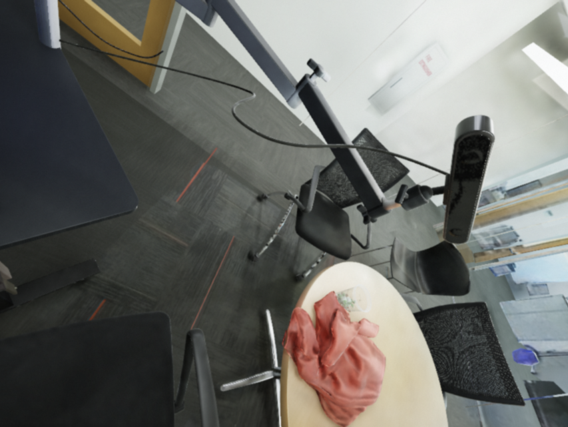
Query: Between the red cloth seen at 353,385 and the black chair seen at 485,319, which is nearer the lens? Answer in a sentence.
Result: Between the black chair seen at 485,319 and the red cloth seen at 353,385, the lens is nearest to the red cloth.
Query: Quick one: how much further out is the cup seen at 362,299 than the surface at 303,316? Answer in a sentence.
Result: Along the optical axis, the cup seen at 362,299 is offset behind the surface at 303,316 by 13.2 cm.
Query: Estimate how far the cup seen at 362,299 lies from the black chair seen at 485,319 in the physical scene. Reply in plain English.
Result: Straight-line distance, the black chair seen at 485,319 to the cup seen at 362,299: 100.3 cm.
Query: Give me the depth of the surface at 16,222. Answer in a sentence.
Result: From the viewpoint of this photo, the surface at 16,222 is 29.8 cm away.
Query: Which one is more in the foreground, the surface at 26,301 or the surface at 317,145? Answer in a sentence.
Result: Between the surface at 26,301 and the surface at 317,145, the one that comes first in depth is the surface at 317,145.
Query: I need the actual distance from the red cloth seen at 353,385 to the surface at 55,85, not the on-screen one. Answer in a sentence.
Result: The real-world distance between the red cloth seen at 353,385 and the surface at 55,85 is approximately 99.5 cm.
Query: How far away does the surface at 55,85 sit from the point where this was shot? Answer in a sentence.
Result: In this image, the depth of the surface at 55,85 is roughly 39.1 cm.
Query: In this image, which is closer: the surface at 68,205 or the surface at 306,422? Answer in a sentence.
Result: Of the surface at 68,205 and the surface at 306,422, the one in front from the camera's view is the surface at 68,205.
